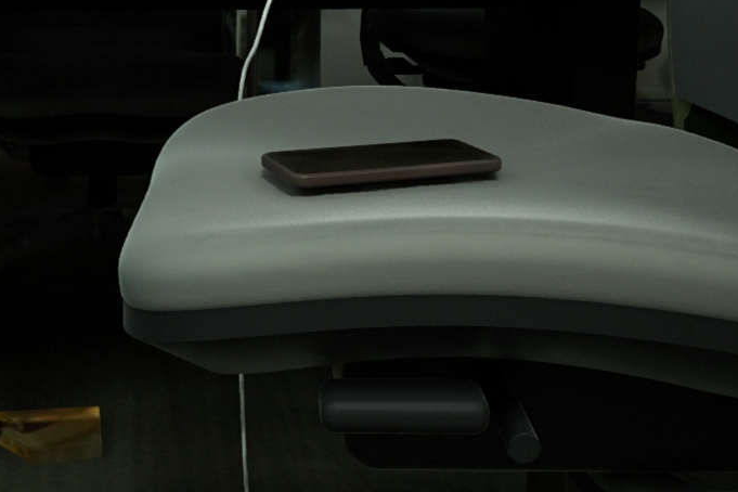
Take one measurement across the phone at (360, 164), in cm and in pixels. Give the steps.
Physical size: about 15.4 cm
Edges: (269, 171), (493, 154)
Size in pixels = sqrt((493 - 269)^2 + (171 - 154)^2) = 225 px
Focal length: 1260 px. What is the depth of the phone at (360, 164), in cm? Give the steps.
Distance from the camera = focal length * physical size / size in pixels = 1260 * 15.4 / 225 = 86.2 cm
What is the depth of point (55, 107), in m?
1.992
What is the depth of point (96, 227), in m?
2.254
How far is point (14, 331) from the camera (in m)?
2.134
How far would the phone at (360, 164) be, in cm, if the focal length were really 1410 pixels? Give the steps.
Distance from the camera = focal length * physical size / size in pixels = 1410 * 15.4 / 225 = 96.5 cm
